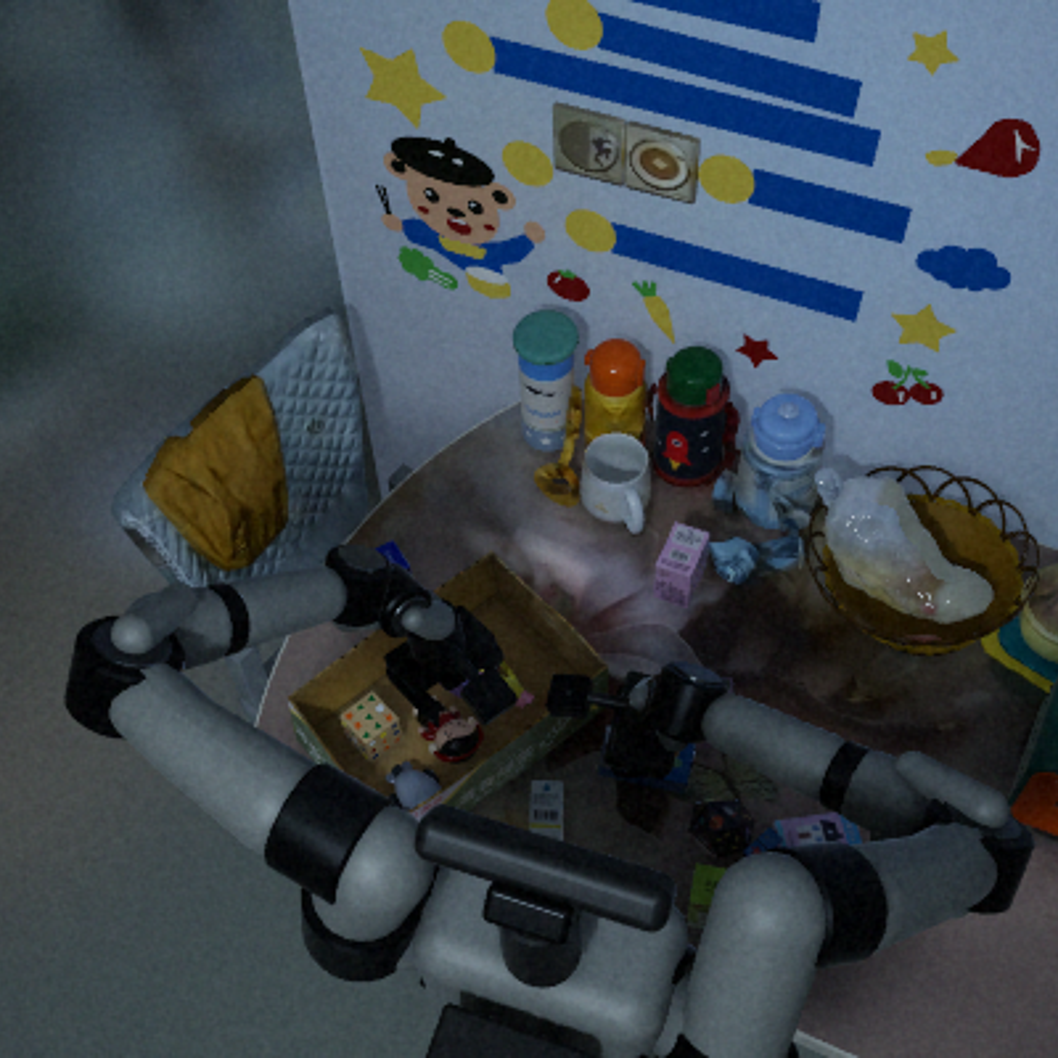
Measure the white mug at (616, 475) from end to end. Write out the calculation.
True size: about 11.0 cm
Opposite edges: (610, 520), (622, 433)
Size in pixels = sqrt((622 - 610)^2 + (520 - 433)^2) = 88 px
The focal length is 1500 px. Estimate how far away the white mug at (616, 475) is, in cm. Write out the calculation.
Distance = focal length * true size / size in pixels = 1500 * 11.0 / 88 = 187.5 cm
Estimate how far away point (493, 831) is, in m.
1.028
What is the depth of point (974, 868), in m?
1.168
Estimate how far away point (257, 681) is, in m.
2.095
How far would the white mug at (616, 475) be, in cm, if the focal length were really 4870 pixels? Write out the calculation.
Distance = focal length * true size / size in pixels = 4870 * 11.0 / 88 = 608.8 cm
